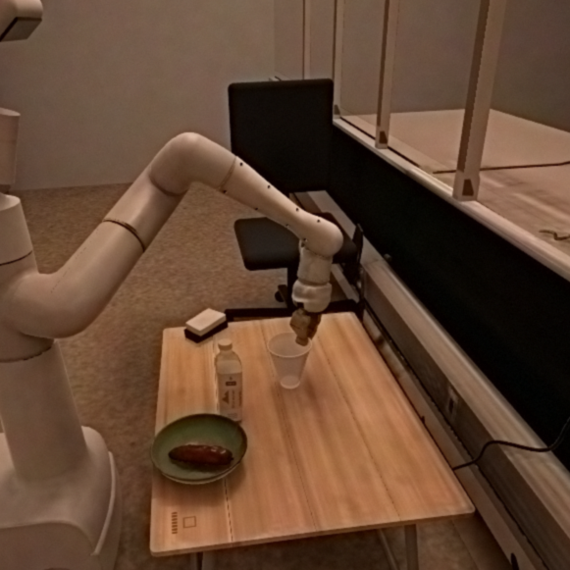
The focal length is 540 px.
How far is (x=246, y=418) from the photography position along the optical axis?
128.1 cm

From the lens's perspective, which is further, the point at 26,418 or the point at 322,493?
the point at 26,418

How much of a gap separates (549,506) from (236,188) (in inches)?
36.01

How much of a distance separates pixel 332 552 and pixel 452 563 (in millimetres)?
319

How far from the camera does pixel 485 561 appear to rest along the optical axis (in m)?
1.437

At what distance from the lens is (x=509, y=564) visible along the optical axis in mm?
1430

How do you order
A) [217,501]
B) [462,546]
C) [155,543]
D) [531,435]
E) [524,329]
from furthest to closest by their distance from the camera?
[462,546] > [524,329] > [531,435] > [217,501] > [155,543]

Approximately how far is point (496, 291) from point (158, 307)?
1732mm

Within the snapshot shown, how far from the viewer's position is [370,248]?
2.342 metres

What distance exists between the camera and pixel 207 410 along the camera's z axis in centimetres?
130.7

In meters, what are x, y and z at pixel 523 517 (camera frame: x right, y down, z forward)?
(0.513, 0.501, 1.170)

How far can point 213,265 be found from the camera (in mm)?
3185

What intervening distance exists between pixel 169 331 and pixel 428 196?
97.2cm

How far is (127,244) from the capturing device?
1.143 meters

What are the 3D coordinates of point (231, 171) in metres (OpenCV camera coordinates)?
(-0.117, -0.243, 1.170)

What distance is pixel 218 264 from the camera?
125.88 inches

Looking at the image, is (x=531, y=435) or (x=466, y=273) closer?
(x=531, y=435)
